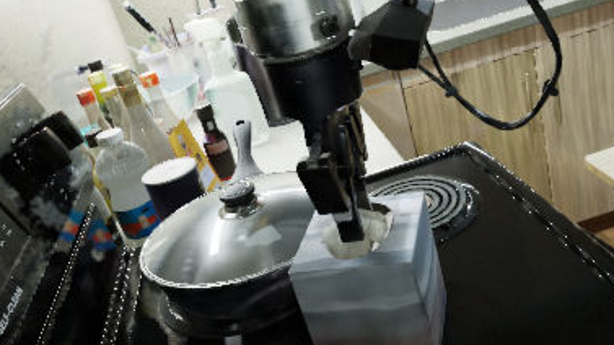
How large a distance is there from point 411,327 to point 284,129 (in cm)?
90.6

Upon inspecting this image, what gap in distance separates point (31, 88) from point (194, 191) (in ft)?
1.420

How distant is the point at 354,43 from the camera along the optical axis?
0.458 metres

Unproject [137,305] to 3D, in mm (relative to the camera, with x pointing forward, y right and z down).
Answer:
(805, -217, 171)

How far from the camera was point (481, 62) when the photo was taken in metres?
1.789

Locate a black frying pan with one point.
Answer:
(271, 288)

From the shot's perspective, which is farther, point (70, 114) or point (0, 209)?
point (70, 114)

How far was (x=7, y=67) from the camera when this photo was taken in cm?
107.7

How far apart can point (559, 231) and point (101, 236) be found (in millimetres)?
610

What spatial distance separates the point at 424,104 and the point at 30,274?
139.4 cm

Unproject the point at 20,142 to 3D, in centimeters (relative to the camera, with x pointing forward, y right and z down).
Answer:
(72.8, -33.1, -3.5)

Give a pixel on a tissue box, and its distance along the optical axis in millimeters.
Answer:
(355, 339), 558 millimeters

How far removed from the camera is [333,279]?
53.2 cm

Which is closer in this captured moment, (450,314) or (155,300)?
(450,314)

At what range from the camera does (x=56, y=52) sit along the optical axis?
136.9 cm

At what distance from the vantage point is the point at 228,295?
655mm

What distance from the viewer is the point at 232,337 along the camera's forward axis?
69.6cm

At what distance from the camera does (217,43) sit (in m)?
1.273

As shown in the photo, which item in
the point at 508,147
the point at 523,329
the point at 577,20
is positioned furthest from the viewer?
the point at 508,147
